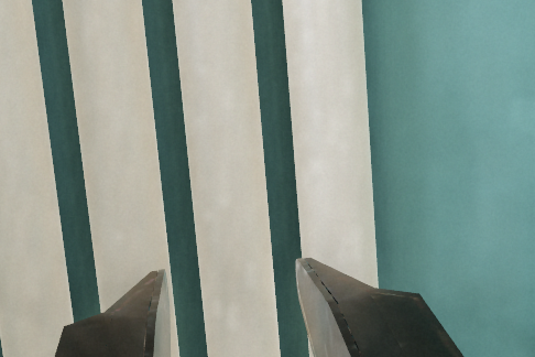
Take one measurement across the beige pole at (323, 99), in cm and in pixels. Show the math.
True size ~ 1.5 cm
Opposite edges: (290, 102), (367, 97)
Size in the image = sqrt((367 - 290)**2 + (102 - 97)**2) = 77 px
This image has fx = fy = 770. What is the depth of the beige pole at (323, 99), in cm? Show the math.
Distance = focal length * true size / size in the image = 770 * 1.5 / 77 = 15.0 cm
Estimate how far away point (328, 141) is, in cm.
15.3
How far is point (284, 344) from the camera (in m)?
0.179
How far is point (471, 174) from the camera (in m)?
0.173
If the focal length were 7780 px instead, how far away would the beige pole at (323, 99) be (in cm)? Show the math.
Distance = focal length * true size / size in the image = 7780 * 1.5 / 77 = 151.6 cm
